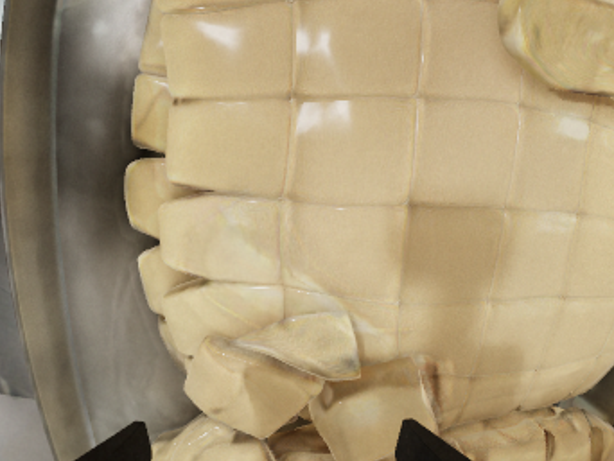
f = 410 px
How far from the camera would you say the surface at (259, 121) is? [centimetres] 15
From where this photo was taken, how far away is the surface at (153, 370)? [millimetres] 217
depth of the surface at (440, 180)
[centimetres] 15
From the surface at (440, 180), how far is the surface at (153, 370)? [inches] 7
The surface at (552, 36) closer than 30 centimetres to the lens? Yes.
